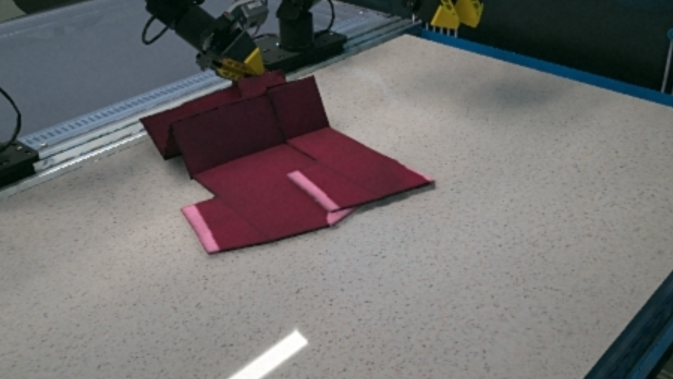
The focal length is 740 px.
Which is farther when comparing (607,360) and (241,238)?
(241,238)

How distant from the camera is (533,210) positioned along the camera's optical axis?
35.60 inches

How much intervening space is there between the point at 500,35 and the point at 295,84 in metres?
0.53

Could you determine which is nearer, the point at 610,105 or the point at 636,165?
the point at 636,165

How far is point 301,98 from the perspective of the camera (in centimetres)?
107.6

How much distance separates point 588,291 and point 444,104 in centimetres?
48.6

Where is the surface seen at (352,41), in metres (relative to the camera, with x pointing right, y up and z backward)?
(0.032, 0.293, -1.446)

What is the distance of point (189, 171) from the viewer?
99.1 centimetres

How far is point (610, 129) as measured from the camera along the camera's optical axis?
42.72 inches

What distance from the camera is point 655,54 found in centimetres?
121.2

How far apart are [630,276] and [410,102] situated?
50.4cm

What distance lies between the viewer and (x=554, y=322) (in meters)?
0.73

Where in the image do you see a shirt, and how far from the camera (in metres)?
(305,173), 0.982 metres

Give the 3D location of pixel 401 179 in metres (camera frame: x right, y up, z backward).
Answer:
(0.086, 0.014, -0.962)

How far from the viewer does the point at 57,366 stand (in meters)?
0.71

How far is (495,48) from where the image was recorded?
4.694ft

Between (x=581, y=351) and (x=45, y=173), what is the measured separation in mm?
732
